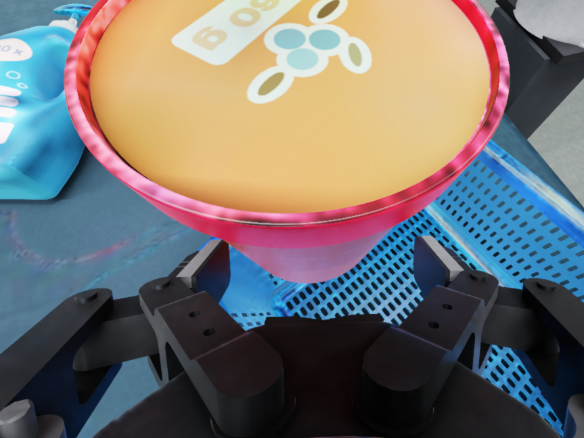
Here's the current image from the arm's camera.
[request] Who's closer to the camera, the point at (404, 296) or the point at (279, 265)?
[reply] The point at (279, 265)
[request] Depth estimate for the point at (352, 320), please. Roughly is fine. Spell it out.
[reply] Three inches
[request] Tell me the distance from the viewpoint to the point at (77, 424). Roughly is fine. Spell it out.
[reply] Four inches
